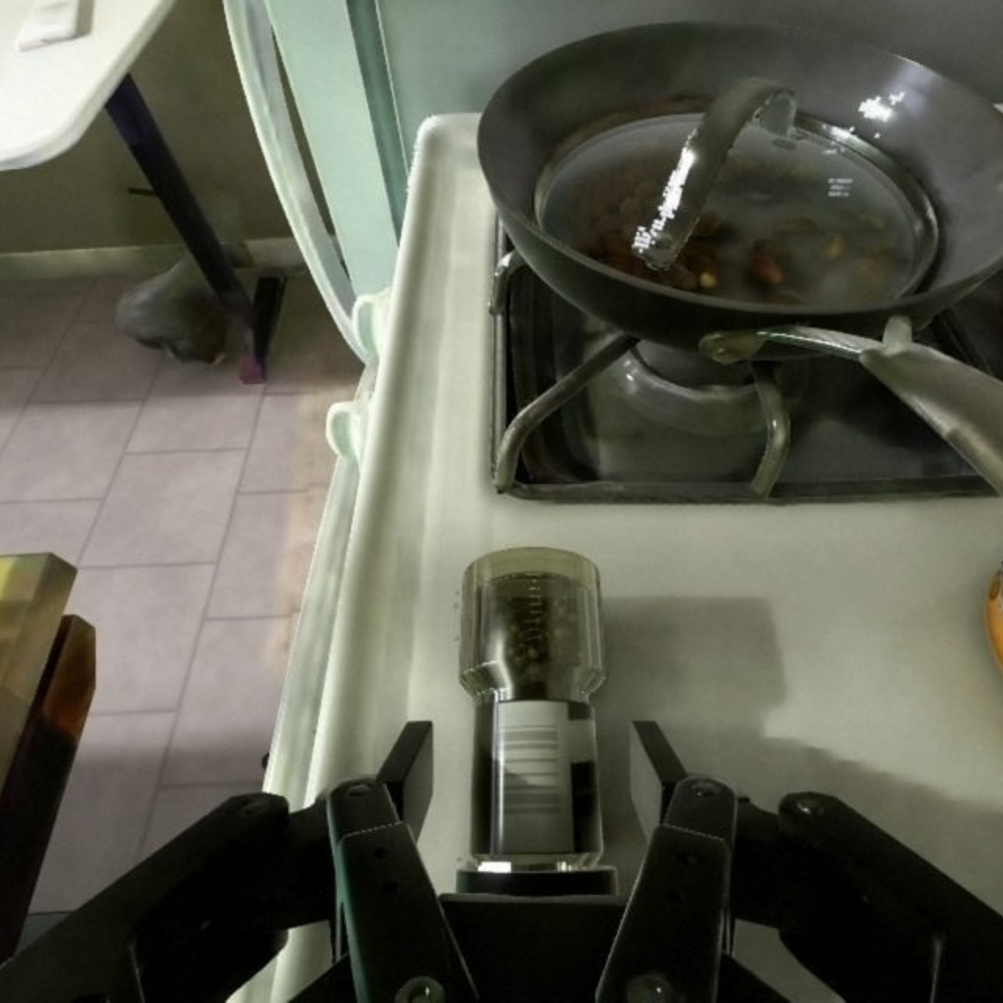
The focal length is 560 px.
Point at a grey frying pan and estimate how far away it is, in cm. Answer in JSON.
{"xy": [905, 105], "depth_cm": 25.0}
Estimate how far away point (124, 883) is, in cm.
8.6
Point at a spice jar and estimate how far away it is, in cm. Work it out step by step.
Location: (516, 812)
Opposite edges: (533, 547), (533, 871)
Size in pixels = 871 − 547 = 324 px
Actual size ≈ 8.0 cm
Distance from the camera = focal length × actual size ÷ size in pixels = 560 × 8.0 ÷ 324 = 13.8 cm
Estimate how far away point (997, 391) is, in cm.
12.2
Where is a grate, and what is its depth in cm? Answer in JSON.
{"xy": [779, 436], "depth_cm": 20.1}
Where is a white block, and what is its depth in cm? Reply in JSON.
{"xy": [55, 19], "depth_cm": 87.3}
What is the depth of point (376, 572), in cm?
20.1
